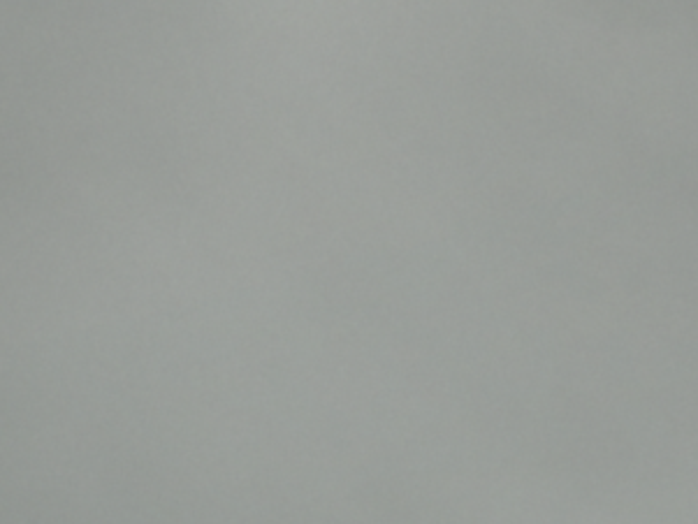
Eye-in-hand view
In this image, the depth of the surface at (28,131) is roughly 24.8 centimeters.
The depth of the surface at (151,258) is 23.2 centimeters.
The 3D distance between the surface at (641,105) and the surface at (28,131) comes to 13.8 centimeters.
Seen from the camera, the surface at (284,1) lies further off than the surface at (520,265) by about 3.4 centimeters.
